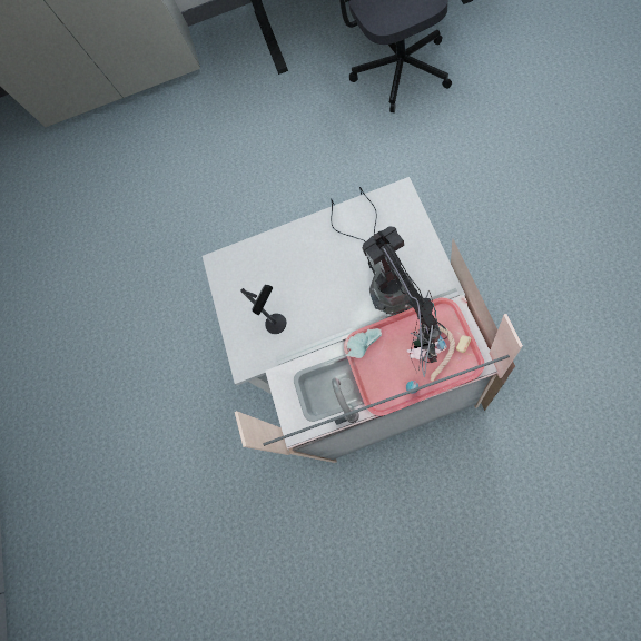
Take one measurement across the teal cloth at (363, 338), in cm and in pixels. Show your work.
Actual span ~ 12.1 cm
Endpoints: (348, 356), (372, 329)
Span in the image = sqrt((372 - 348)**2 + (356 - 329)**2) = 36 px
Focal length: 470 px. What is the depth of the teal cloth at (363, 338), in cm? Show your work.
Depth = focal length * actual span / span in the image = 470 * 12.1 / 36 = 158.0 cm
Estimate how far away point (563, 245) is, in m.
2.426
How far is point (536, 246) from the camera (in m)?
2.442
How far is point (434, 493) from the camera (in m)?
2.107
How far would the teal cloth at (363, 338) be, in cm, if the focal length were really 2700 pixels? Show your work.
Depth = focal length * actual span / span in the image = 2700 * 12.1 / 36 = 907.5 cm
